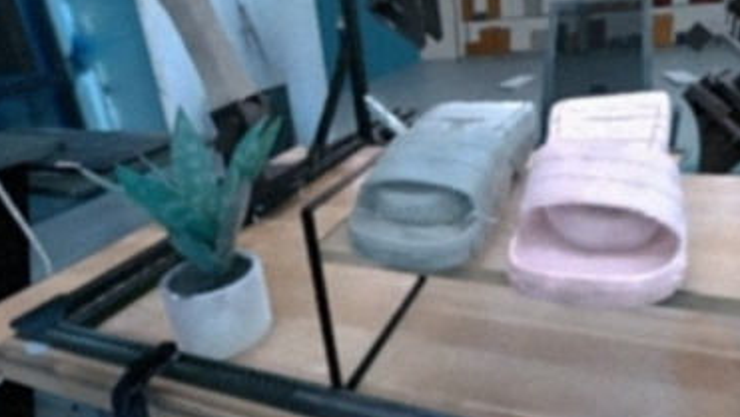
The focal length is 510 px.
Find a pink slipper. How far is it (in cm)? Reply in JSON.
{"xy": [547, 274], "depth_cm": 26.4}
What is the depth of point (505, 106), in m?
0.493
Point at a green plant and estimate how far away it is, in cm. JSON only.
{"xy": [216, 288], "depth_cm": 49.2}
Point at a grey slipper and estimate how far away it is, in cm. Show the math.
Pixel: (435, 160)
Opposite edges: (379, 161), (488, 236)
Size in the image = sqrt((488 - 379)**2 + (236 - 161)**2) = 132 px
True size ~ 10.0 cm
Depth = focal length * true size / size in the image = 510 * 10.0 / 132 = 38.6 cm
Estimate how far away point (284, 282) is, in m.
0.628
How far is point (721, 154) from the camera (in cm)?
59.2
